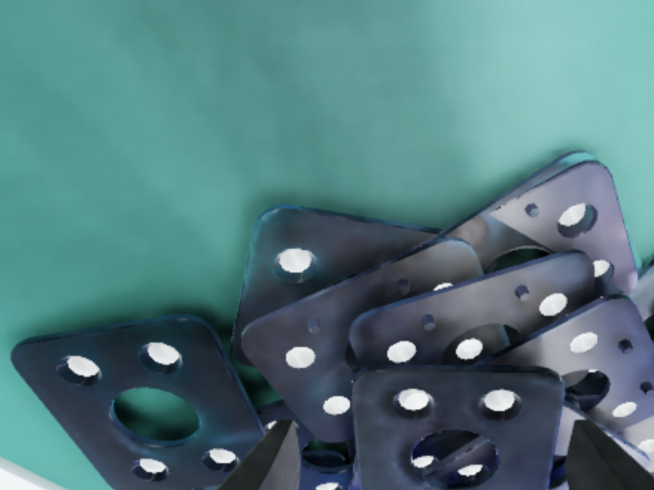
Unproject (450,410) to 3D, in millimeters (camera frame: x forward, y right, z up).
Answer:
(111, 27, -36)

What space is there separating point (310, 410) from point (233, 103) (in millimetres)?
74

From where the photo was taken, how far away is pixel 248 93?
0.095 metres

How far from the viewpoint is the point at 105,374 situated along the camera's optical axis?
0.125 meters

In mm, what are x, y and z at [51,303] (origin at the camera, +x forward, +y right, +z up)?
(121, -56, -12)

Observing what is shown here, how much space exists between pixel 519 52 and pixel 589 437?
7.0 cm

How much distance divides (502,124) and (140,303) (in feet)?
0.280

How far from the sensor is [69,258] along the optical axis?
11.4 centimetres

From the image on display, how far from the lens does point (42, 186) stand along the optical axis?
0.105 meters

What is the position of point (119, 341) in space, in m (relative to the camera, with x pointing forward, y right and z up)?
(0.119, -0.043, -0.021)

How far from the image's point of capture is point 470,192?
0.359ft

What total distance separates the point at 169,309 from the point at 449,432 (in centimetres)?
7.5

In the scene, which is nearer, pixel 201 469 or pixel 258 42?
pixel 258 42

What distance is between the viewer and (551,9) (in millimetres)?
88

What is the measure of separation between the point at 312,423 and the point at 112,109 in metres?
0.083

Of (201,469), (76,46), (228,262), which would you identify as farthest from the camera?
(201,469)

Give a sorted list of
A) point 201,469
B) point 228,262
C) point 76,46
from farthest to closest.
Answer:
point 201,469
point 228,262
point 76,46

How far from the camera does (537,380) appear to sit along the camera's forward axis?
10.4cm

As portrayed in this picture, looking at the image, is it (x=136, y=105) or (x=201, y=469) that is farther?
(x=201, y=469)

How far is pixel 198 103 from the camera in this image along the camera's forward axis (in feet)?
0.316

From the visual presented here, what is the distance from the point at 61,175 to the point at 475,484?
0.359ft

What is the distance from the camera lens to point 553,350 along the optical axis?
11.1 cm
